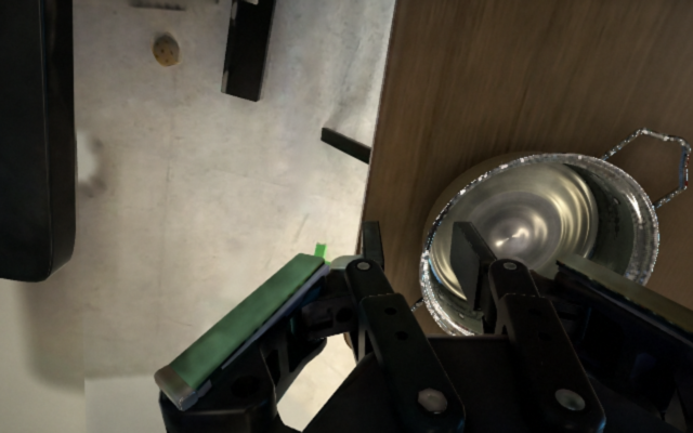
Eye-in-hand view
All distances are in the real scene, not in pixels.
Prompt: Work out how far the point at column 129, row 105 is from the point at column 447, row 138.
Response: Approx. 90.8cm.

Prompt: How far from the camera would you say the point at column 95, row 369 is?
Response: Approx. 118.5cm.

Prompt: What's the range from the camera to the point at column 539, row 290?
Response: Approx. 12.0cm.

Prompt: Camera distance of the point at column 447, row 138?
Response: Approx. 17.3cm.

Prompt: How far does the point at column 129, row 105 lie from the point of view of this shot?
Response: Approx. 86.8cm.

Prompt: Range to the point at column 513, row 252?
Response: Approx. 19.4cm.

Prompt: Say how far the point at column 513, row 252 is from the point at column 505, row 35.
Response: Approx. 10.2cm.

